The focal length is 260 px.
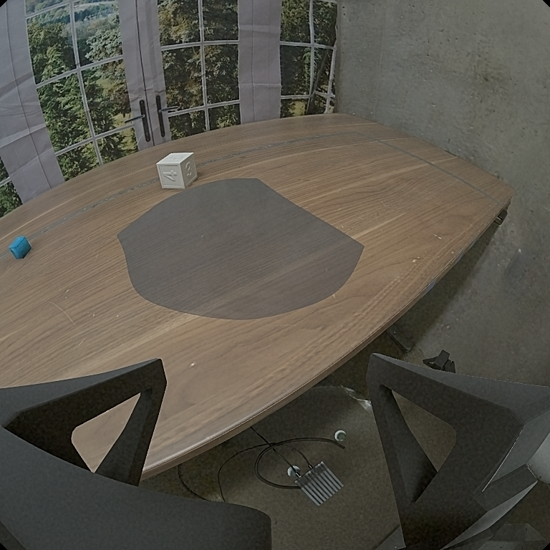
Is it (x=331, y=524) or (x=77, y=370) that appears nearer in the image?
(x=77, y=370)

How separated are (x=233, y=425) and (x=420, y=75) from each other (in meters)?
1.012

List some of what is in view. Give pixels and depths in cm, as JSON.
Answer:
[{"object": "white block", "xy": [182, 170], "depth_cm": 40.6}, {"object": "small blue block", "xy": [18, 249], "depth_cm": 30.0}, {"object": "translucent plastic sheet", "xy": [195, 236], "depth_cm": 32.9}]

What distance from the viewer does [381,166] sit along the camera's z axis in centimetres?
51.2

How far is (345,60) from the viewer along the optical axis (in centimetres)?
79.1

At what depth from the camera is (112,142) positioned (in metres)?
0.564

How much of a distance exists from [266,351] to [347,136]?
0.682 m

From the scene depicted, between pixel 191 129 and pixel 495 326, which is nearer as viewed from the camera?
pixel 191 129

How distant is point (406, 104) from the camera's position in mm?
703

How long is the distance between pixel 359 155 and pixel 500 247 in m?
0.570

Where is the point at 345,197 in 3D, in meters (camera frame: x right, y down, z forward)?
(0.114, -0.125, 0.404)

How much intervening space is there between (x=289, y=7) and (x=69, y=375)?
1048mm

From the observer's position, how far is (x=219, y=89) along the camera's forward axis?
2.113 feet

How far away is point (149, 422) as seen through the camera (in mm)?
85

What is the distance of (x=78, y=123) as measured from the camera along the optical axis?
1.539ft

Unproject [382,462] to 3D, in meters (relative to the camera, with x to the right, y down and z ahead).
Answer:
(0.417, 0.725, 0.786)

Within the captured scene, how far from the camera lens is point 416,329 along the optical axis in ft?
3.615

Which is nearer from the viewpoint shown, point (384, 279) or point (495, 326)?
point (384, 279)
